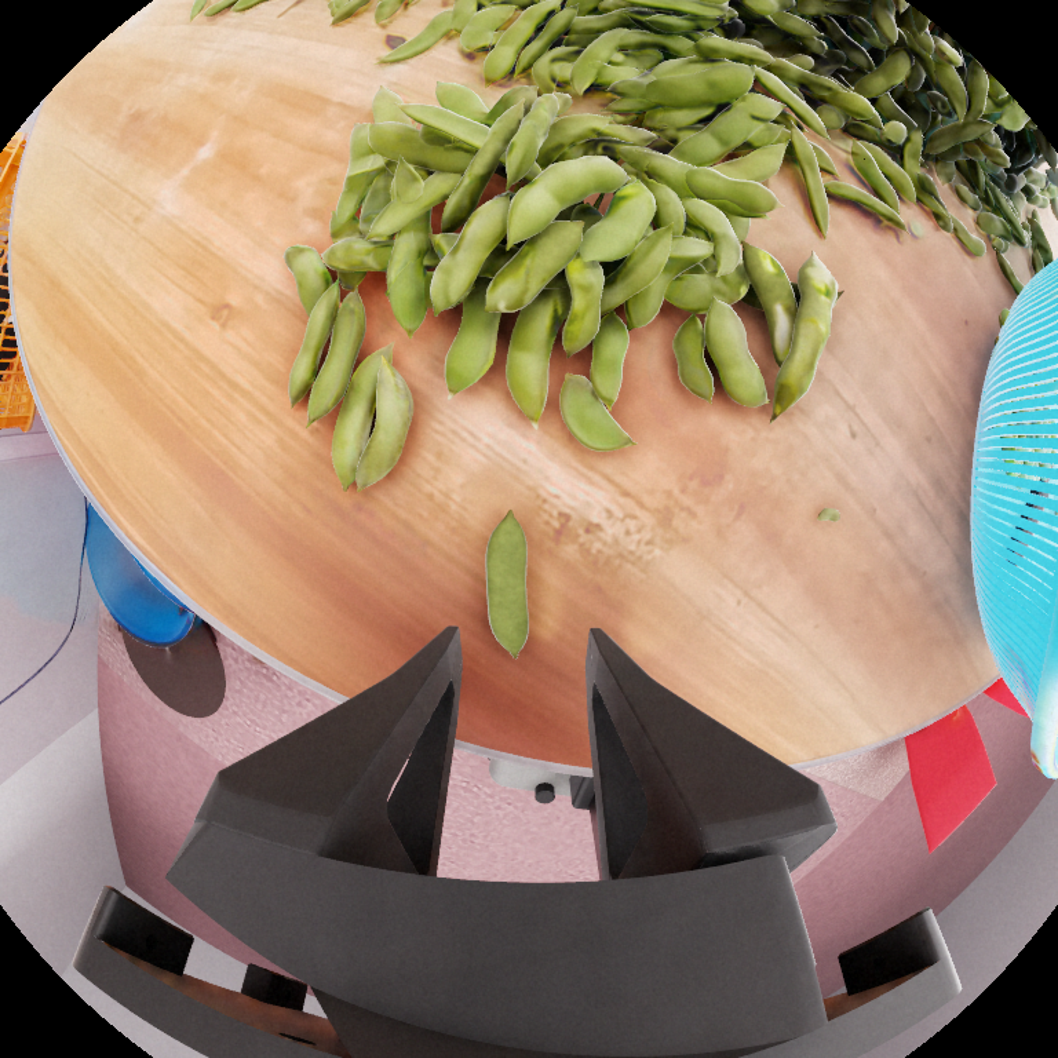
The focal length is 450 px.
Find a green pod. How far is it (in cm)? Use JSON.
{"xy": [503, 595], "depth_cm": 14.1}
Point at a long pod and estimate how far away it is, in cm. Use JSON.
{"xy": [813, 272], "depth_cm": 10.6}
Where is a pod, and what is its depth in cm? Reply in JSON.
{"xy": [372, 250], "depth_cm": 10.9}
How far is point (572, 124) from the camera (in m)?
0.097
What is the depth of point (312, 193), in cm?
11.9
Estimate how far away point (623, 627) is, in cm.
15.2
